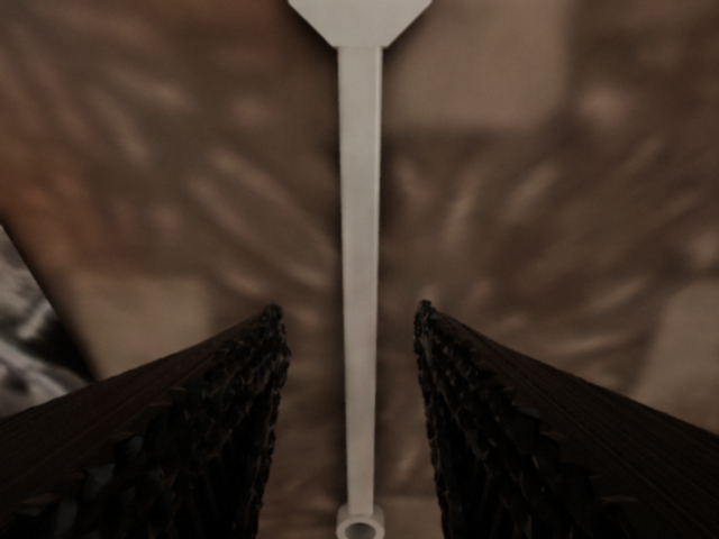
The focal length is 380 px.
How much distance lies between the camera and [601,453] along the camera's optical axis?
1.29 inches

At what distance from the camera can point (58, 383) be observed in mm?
130

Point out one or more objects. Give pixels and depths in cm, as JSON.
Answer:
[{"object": "silver wrench", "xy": [366, 40], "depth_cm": 8.2}]

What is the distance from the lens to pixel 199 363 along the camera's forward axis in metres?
0.06

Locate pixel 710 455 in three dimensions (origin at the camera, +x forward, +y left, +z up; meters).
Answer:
(0.033, -0.030, -0.016)

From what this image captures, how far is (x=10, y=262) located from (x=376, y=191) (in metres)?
0.11

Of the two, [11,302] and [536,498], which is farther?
[11,302]

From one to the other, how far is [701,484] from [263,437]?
0.223 ft

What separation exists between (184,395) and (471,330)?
5.1 cm

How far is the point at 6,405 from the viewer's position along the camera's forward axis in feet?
0.44

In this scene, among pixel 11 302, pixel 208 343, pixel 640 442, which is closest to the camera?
pixel 640 442

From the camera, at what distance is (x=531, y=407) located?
0.131ft

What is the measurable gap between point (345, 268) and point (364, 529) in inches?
4.86

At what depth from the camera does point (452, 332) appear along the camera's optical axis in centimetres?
6.8

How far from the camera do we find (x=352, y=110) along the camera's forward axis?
0.09 metres

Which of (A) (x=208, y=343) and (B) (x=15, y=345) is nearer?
(A) (x=208, y=343)

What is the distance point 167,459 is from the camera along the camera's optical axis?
4.2cm

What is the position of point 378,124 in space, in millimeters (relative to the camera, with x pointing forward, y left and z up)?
(90, -4, 34)
